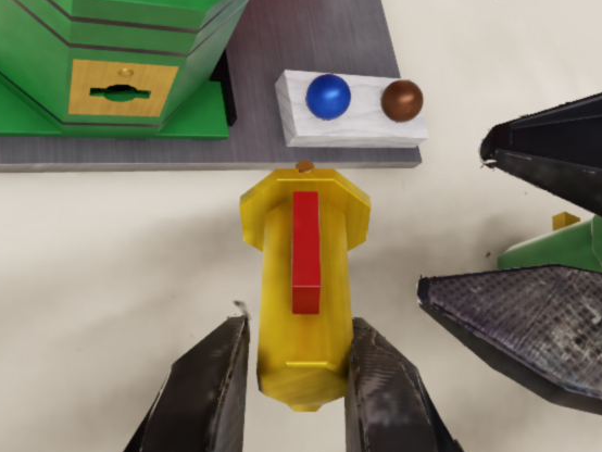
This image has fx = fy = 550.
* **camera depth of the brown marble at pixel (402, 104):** 0.188m
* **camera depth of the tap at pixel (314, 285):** 0.074m
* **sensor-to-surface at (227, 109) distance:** 0.174m
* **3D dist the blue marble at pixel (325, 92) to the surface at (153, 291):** 0.081m
